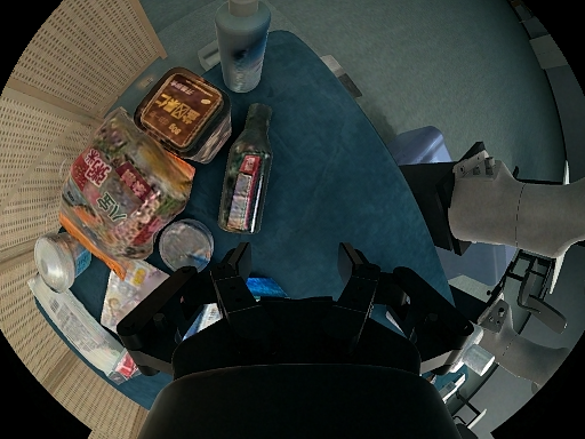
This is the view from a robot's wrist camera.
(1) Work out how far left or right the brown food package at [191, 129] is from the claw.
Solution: left 7.5 cm
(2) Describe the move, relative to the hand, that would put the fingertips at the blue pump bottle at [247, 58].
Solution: left 4.4 cm; up 16.8 cm; forward 5.4 cm
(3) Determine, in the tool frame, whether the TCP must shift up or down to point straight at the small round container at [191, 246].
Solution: down
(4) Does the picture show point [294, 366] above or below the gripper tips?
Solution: below
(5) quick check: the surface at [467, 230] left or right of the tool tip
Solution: right
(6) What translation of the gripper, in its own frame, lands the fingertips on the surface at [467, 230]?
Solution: right 31.8 cm; down 3.4 cm; forward 15.0 cm
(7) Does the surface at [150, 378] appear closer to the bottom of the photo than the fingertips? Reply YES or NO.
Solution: YES
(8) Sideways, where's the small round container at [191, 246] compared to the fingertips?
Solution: left 12.0 cm
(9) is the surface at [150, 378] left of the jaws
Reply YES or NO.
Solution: YES
